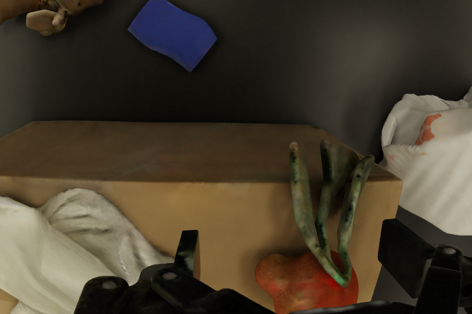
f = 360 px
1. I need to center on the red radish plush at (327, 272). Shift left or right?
Right.
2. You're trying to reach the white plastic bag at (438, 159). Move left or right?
Right.
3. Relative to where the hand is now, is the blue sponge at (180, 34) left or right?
Left.
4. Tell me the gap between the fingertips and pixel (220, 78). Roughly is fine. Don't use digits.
Thirty-nine centimetres.
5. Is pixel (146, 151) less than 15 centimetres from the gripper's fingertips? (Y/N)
N.
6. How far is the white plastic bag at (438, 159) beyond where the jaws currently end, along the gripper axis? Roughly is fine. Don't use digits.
Twenty-six centimetres.
